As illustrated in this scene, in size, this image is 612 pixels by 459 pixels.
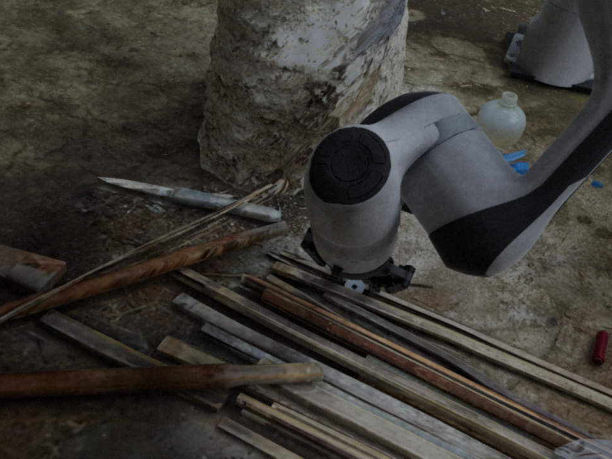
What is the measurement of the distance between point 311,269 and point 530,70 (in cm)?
78.7

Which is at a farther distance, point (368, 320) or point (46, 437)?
point (368, 320)

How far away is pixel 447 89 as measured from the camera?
1471 mm

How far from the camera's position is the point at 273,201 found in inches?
43.52

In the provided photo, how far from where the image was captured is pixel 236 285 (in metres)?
0.957

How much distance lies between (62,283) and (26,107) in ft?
1.338

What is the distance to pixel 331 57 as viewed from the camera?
3.328 feet

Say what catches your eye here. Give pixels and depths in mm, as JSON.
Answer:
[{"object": "wooden slat", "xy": [261, 412], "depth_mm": 793}, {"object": "wooden pole", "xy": [220, 243], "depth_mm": 957}]

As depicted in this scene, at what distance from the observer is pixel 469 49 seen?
5.361ft

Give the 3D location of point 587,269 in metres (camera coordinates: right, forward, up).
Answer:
(0.391, 1.097, -0.056)

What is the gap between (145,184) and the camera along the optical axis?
42.31 inches

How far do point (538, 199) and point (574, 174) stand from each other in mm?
35

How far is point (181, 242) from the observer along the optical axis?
1.004m

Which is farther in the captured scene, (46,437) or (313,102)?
(313,102)

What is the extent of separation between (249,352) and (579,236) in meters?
0.566

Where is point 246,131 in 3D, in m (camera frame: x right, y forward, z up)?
(-0.082, 1.070, 0.134)

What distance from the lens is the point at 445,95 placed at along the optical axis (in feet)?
2.360

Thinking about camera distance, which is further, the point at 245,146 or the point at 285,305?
the point at 245,146
